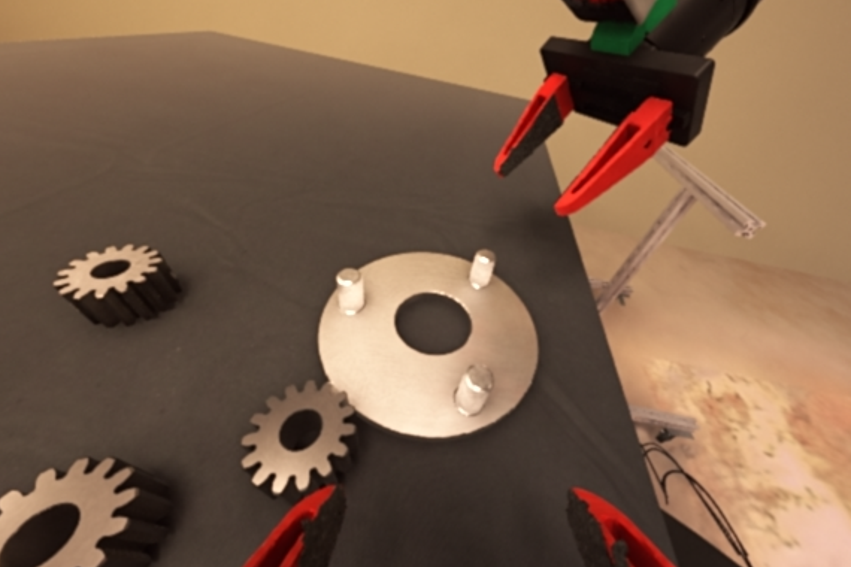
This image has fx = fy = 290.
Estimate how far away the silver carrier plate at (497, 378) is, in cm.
17.4
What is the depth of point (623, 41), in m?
0.16
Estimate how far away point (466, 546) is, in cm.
11.7
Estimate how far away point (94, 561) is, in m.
0.08
